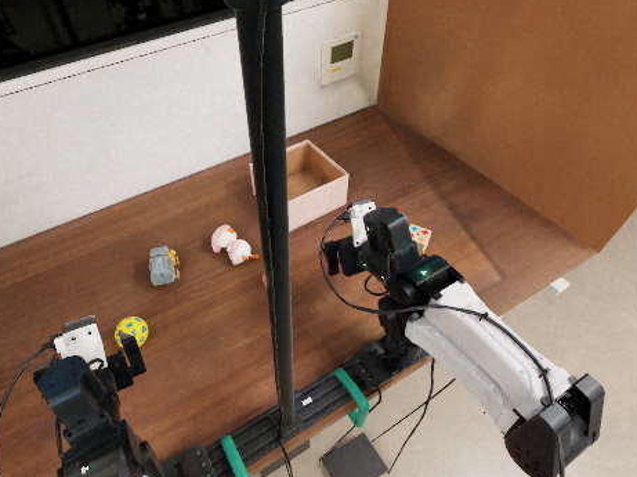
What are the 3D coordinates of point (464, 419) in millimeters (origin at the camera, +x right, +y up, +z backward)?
(502, -633, -1452)

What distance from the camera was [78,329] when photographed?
534 millimetres

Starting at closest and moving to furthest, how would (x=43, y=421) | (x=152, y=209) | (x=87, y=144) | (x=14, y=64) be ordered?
(x=43, y=421) → (x=14, y=64) → (x=87, y=144) → (x=152, y=209)

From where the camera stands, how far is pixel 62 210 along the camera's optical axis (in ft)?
3.341

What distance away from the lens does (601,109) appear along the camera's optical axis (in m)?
0.867

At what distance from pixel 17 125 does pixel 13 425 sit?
623mm

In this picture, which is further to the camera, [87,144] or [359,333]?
[87,144]

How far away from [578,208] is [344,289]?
568 millimetres

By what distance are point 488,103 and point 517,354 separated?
0.752 metres

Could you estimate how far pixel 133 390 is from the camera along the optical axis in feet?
2.440

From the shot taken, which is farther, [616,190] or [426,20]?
[426,20]

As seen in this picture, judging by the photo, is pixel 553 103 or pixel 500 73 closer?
pixel 553 103

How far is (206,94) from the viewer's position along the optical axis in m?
1.055

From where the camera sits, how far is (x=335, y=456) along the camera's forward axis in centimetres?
131.2

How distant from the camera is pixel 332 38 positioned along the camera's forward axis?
1.173 meters

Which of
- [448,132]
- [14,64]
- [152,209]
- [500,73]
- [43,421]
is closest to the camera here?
[43,421]

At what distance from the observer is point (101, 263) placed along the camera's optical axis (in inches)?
37.45

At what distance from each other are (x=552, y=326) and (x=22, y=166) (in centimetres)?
188.9

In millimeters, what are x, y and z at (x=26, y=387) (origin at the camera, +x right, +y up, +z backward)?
(-578, -296, -739)

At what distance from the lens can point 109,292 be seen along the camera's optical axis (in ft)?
2.935

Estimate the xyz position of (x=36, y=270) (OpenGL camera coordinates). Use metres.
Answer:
(-0.699, -0.079, -0.933)

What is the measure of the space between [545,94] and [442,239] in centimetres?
37.8

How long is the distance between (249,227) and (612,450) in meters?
1.392
